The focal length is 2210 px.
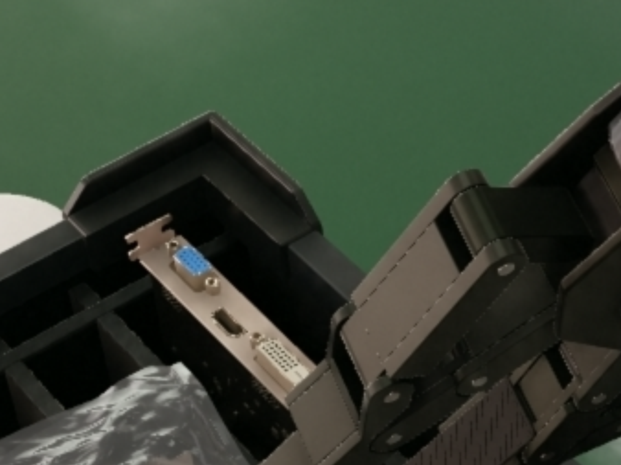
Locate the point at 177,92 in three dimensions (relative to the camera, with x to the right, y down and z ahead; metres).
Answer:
(-0.136, -0.143, 2.265)

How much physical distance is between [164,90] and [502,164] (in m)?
0.370

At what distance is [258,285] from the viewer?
2.741 ft

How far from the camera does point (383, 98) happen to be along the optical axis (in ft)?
7.295

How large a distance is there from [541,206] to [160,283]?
294 mm

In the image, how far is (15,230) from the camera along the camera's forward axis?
3.356ft

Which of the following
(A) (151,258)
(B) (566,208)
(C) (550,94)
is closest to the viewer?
(B) (566,208)

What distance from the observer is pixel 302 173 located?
2.153 meters

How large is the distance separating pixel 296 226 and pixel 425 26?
5.046ft

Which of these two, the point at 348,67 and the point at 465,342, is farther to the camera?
the point at 348,67

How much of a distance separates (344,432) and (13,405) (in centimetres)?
27.9

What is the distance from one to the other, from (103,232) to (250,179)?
57 millimetres

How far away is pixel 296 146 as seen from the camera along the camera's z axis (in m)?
2.184

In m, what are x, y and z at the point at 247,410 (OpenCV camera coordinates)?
(-0.022, 0.061, 0.762)

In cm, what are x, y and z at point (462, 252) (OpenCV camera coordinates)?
(3.4, 0.5, 50.3)

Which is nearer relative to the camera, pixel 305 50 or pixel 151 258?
pixel 151 258

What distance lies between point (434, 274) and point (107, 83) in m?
1.807

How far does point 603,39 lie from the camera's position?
7.396 feet

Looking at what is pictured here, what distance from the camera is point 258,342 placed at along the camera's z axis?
29.06 inches

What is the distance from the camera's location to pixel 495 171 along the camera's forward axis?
2.125 m

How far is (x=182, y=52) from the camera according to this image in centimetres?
231.3

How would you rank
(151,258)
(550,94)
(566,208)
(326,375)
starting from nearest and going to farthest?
(566,208), (326,375), (151,258), (550,94)
